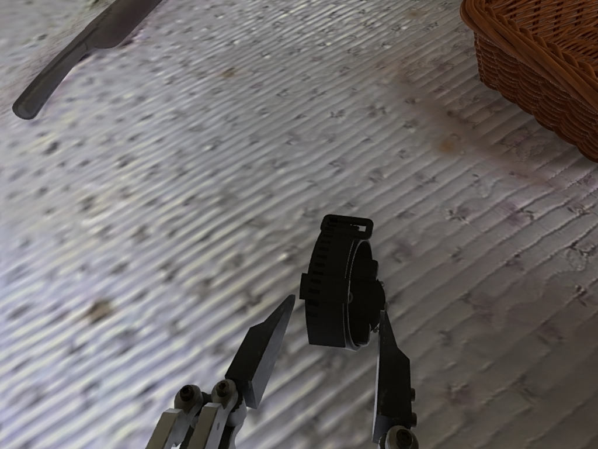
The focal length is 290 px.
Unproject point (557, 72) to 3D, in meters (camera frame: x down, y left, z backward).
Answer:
(-0.097, -0.165, -0.188)

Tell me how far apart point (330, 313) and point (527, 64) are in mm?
218

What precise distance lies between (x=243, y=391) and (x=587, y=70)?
0.872 ft

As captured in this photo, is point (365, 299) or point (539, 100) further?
point (539, 100)

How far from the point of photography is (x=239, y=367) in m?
0.126

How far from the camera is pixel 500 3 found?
255mm

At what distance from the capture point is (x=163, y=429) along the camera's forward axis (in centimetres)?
9.8

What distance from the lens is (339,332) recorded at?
15.0 centimetres

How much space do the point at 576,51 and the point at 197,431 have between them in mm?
401

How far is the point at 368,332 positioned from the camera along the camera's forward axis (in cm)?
16.8

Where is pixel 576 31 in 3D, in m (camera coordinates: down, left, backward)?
(-0.186, -0.268, -0.285)

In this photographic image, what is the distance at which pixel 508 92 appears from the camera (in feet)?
0.844

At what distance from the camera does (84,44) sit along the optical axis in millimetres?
436

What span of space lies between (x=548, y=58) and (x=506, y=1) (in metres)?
0.106

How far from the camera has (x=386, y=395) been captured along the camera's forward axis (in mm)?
112

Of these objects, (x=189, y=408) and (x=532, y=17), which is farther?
(x=532, y=17)

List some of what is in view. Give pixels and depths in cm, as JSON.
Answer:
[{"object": "black wristwatch", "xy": [339, 290], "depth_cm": 14.7}]

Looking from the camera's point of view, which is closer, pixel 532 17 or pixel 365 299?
pixel 365 299
